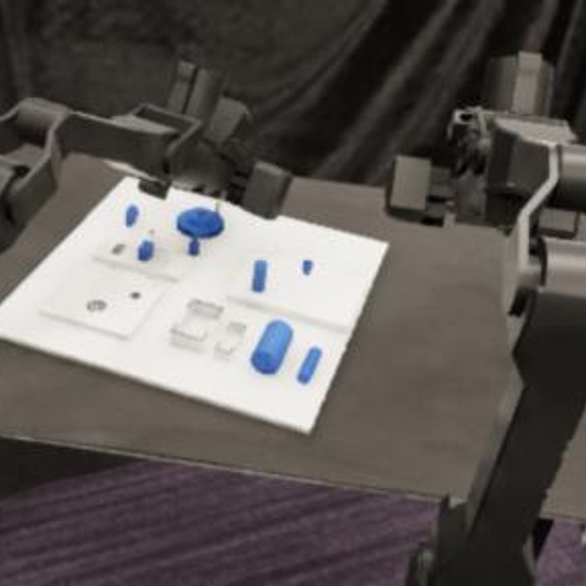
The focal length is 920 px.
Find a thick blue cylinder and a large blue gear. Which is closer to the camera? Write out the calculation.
Thick blue cylinder: at (281, 334), depth ≈ 100.4 cm
Large blue gear: at (212, 228), depth ≈ 120.6 cm
Depths: 100.4 < 120.6
Closer: thick blue cylinder
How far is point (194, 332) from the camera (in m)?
1.044
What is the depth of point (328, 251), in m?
1.204
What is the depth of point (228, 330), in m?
1.038
